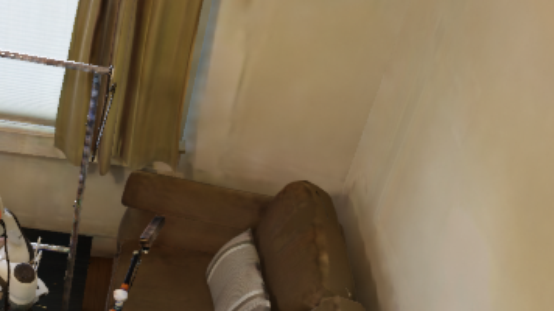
Distance of the point at (503,202) from the lens? 2.58 metres
From where this photo was taken, how far away is the striped pillow at (246,294)? 3.27 metres
With the point at (327,269) as zero, what's the depth of the point at (340,198)? 0.94 metres
Is the point at (508,45) or the point at (126,220) the nearer one? The point at (508,45)
What distance is the point at (209,258) from the camera at? 3.75 metres
Distance from camera to the point at (363,188): does it exceed 9.1 metres? No
